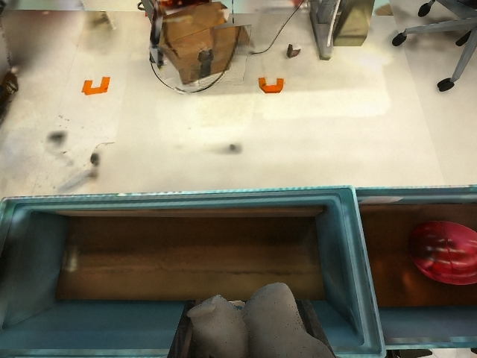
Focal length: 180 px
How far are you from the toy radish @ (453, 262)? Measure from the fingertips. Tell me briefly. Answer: Approximately 0.151 m.
